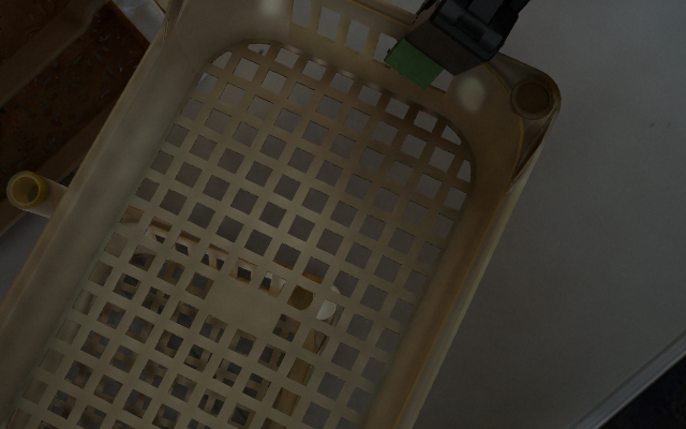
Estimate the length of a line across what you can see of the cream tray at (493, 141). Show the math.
Actual size ~ 17.6 cm
Edge pixels: (82, 161), (455, 335)
Size in pixels = sqrt((455 - 82)**2 + (335 - 161)**2) = 412 px
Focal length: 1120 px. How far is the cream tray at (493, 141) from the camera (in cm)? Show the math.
Distance = focal length * actual size / size in pixels = 1120 * 17.6 / 412 = 47.8 cm
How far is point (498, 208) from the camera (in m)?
0.482
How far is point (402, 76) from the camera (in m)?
0.511
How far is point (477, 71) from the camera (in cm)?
48.9
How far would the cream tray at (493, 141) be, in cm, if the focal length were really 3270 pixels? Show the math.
Distance = focal length * actual size / size in pixels = 3270 * 17.6 / 412 = 139.7 cm
